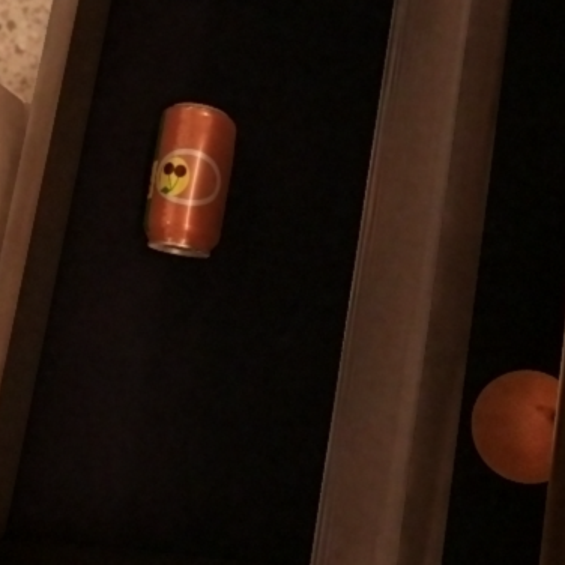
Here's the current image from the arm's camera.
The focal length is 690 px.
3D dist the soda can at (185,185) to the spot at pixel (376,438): 13 inches
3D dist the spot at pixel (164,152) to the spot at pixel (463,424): 13 inches
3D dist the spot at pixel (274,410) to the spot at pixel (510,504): 11 inches
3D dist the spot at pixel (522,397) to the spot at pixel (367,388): 3 inches
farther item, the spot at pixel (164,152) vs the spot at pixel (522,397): the spot at pixel (164,152)
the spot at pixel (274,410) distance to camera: 24 inches
